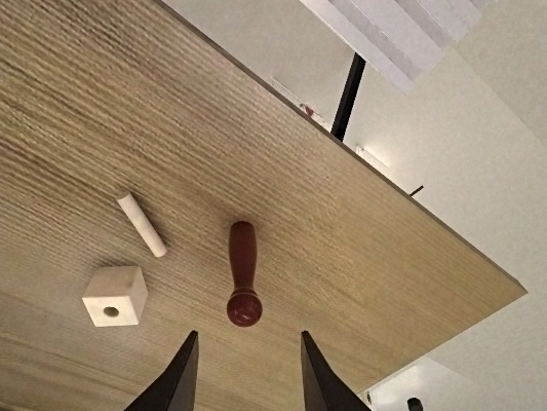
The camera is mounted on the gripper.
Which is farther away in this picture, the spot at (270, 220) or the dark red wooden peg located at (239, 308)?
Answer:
spot at (270, 220)
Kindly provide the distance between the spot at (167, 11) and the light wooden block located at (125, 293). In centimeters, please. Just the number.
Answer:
16.3
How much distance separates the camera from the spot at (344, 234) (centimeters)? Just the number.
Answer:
23.5
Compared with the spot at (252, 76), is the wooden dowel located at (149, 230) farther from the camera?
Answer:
yes
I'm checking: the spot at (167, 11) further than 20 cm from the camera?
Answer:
no
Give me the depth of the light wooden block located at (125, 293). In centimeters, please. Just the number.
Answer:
21.6
